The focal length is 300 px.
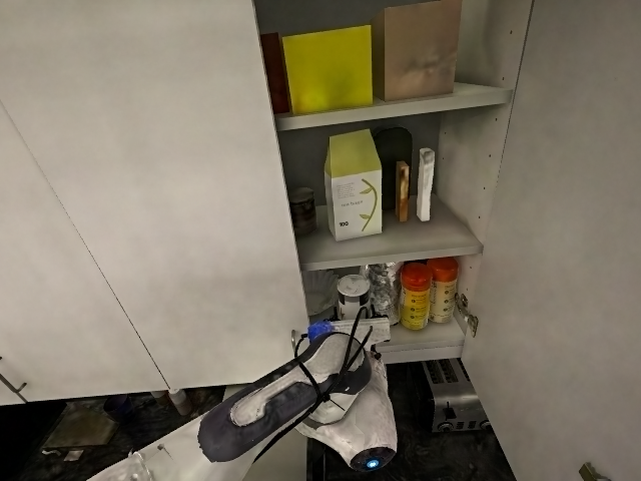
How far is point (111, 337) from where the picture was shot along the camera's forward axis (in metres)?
0.702

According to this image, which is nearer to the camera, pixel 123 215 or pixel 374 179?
pixel 123 215

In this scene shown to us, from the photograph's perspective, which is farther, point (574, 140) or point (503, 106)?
point (503, 106)

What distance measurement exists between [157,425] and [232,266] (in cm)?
101.5

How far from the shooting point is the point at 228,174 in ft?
1.681

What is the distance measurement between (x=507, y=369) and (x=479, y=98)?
48.1cm

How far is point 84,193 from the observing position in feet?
1.715

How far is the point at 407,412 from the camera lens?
3.741 ft

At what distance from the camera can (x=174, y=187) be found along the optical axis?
20.54 inches

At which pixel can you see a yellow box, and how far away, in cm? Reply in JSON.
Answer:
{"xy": [325, 63], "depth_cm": 47.5}

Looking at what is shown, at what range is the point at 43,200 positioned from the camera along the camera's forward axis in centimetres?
53.0

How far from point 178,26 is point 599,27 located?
1.634ft

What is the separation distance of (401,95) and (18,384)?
45.03 inches

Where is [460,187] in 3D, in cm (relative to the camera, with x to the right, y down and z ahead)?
(32.5, -12.2, 71.0)

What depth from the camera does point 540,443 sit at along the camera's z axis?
485 millimetres

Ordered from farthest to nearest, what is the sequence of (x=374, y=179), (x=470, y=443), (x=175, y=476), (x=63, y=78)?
(x=470, y=443) > (x=374, y=179) > (x=63, y=78) > (x=175, y=476)

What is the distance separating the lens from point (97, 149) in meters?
0.486

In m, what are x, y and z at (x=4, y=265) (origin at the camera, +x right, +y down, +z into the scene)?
(-0.629, 0.049, 0.595)
